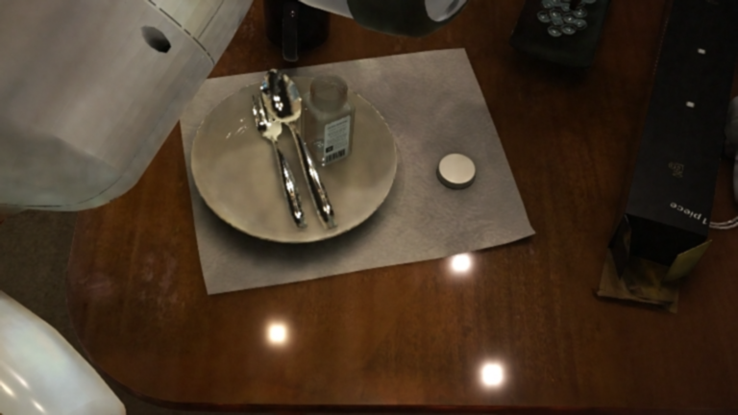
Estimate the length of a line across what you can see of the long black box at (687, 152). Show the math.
Real size: about 10.0 cm
Edges: (633, 138), (719, 161)
Size in the image = sqrt((719 - 633)^2 + (161 - 138)^2) = 89 px
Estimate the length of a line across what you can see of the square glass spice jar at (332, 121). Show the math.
Real size: about 5.9 cm
Edges: (301, 121), (354, 121)
Size in the image = 354 - 301 = 53 px
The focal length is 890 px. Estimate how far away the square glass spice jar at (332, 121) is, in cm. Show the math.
Depth = focal length * real size / size in the image = 890 * 5.9 / 53 = 99.1 cm
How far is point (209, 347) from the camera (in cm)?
85.9
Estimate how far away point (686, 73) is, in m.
1.000
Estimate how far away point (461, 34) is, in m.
1.105
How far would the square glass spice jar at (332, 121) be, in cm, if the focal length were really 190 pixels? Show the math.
Depth = focal length * real size / size in the image = 190 * 5.9 / 53 = 21.2 cm
